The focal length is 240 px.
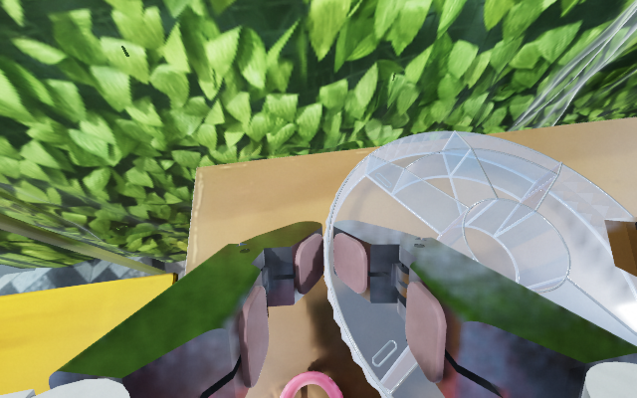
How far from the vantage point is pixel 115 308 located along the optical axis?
11.24 inches

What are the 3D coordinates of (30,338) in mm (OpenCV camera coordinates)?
(-319, 155, 268)

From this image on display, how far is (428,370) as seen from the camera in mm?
81

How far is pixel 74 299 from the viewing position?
0.288 meters

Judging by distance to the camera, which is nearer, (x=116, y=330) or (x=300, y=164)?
(x=116, y=330)

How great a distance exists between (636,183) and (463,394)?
371 millimetres

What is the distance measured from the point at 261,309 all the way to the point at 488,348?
2.76 inches

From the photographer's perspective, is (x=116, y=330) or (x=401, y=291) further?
(x=401, y=291)

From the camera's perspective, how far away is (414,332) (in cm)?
9.0

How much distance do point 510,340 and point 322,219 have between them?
0.184m

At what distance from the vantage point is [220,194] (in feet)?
0.821

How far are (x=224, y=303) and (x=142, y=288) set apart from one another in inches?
11.85

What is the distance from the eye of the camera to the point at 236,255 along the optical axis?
0.362 feet

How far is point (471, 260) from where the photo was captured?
9.8cm

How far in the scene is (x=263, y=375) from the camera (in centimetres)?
17.7

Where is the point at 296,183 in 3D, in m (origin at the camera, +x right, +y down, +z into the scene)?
(-0.024, -0.016, 0.258)
